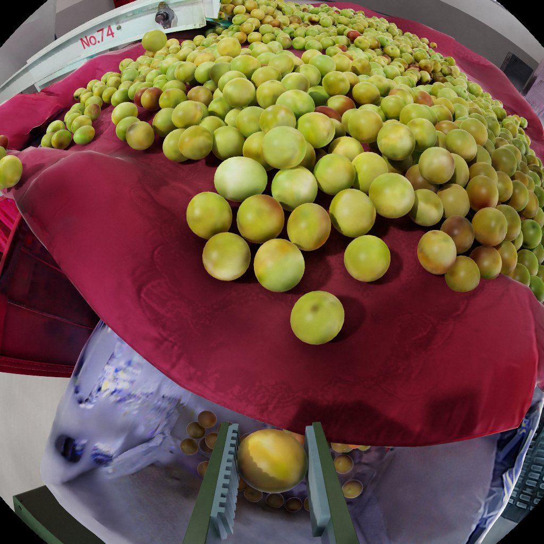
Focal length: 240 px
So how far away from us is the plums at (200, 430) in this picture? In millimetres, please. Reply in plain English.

The camera is 334 mm from the plums at (200, 430).

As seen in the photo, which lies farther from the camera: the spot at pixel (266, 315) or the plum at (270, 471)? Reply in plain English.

The spot at pixel (266, 315) is further.

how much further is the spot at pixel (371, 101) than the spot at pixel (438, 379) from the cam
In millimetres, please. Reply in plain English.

The spot at pixel (371, 101) is farther by 114 mm.

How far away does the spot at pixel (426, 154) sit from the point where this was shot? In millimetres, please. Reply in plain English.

It's roughly 153 mm from the lens.

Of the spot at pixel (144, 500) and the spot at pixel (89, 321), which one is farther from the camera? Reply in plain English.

The spot at pixel (89, 321) is further away.

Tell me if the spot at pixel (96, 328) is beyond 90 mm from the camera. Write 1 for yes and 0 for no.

1

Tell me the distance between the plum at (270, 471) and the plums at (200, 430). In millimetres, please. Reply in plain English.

348 mm or so.

